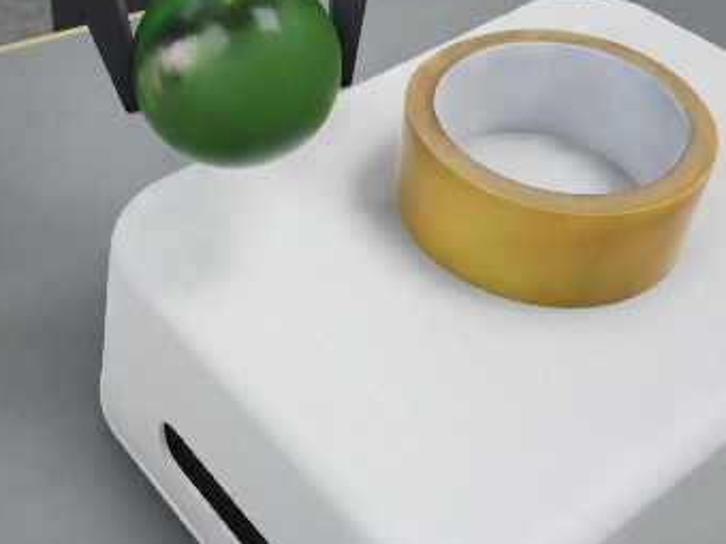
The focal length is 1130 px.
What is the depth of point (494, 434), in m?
0.311
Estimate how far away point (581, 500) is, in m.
0.295
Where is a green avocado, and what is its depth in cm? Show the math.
Position in the image: (244, 52)
Edges: (132, 65), (341, 65)
Size in pixels = 341 - 132 = 209 px
Physical size ~ 5.7 cm
Depth = focal length * physical size / size in pixels = 1130 * 5.7 / 209 = 30.8 cm
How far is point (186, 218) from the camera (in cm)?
38.0
